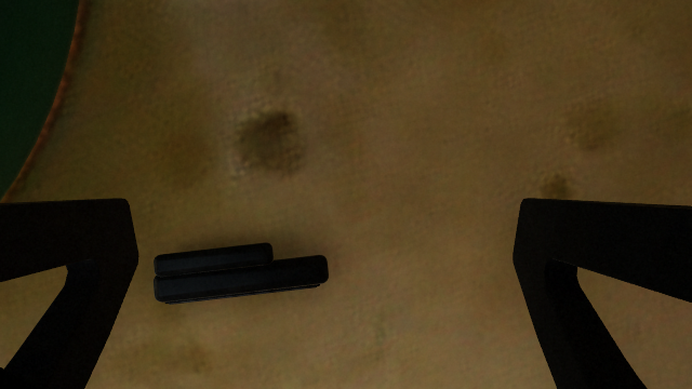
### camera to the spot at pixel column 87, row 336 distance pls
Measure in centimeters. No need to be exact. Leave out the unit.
8

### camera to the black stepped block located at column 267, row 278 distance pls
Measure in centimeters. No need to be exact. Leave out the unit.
13

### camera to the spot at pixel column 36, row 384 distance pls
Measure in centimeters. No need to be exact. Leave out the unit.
7

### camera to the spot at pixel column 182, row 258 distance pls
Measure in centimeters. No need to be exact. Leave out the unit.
12

